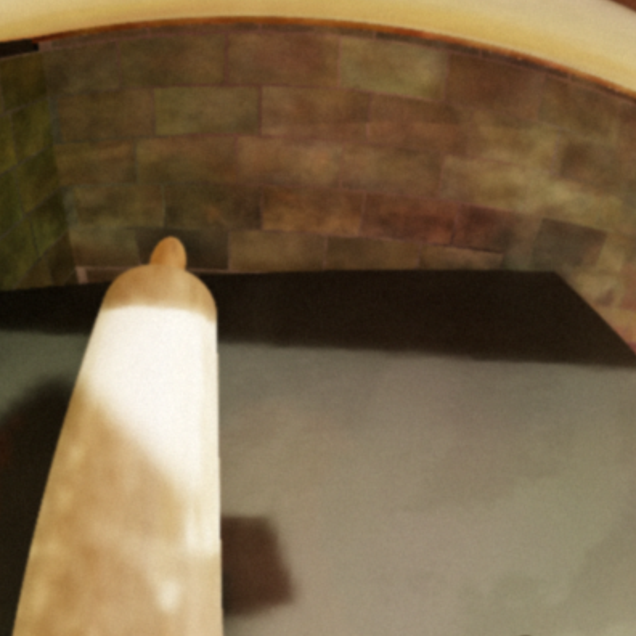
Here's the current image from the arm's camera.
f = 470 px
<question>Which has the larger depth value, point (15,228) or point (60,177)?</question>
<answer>Point (60,177).</answer>
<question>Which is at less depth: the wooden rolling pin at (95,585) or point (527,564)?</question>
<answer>The wooden rolling pin at (95,585).</answer>
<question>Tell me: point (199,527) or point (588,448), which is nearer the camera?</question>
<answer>Point (199,527).</answer>
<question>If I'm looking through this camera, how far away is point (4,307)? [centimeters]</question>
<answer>28.8cm.</answer>
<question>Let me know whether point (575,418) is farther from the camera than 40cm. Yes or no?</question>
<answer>No.</answer>
